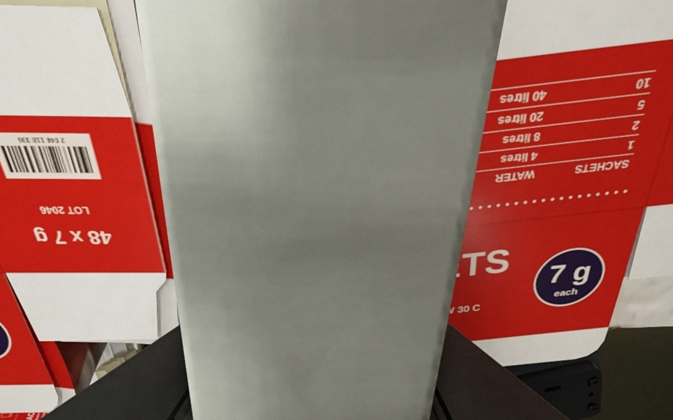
Q: Between the point at x=562, y=378 and the point at x=160, y=176, which is further from where the shot was taken?
A: point at x=562, y=378
Q: distance from camera to the point at x=401, y=64, in centimetres? Digits only.
A: 2.7
Q: At what distance from the camera does the point at x=132, y=185 appear, in centimetres? Digits only.
A: 16.4
Q: Depth to the point at x=45, y=185, please. In centimetres, please. Digits only.
A: 16.2
Q: What's the 3D distance the point at x=160, y=176 to the point at x=562, y=378, in centimetres? Digits only.
A: 40.3
Q: Range to the point at x=33, y=260, in centimetres? Digits only.
A: 17.9
Q: Please estimate how far the point at x=33, y=260 lies from the point at x=45, y=185. In centimetres, please. Digits only.
A: 4.8
